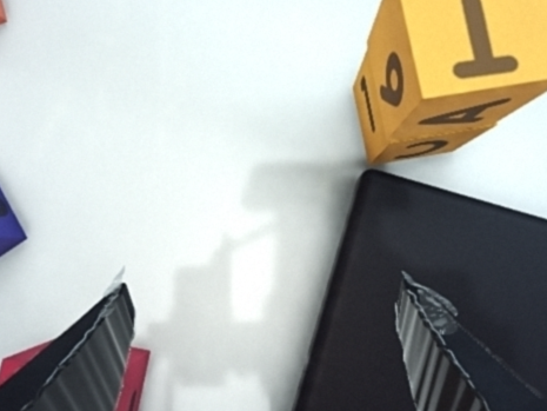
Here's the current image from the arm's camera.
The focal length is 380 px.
In this photo, of point 361,74 and the yellow letter block @ 501,40, the more distant one is point 361,74.
Looking at point 109,4 and point 527,302, what sits nearer the lens is point 527,302.
Given point 544,48 and point 522,126, the farther one from the lens is point 522,126.
The straight-line distance between point 527,302 and the yellow letter block @ 501,40 is 126 millimetres.
Point 286,333 has a depth from the camera of 212 millimetres.
The distance from the camera to point 295,117 is 225 millimetres.
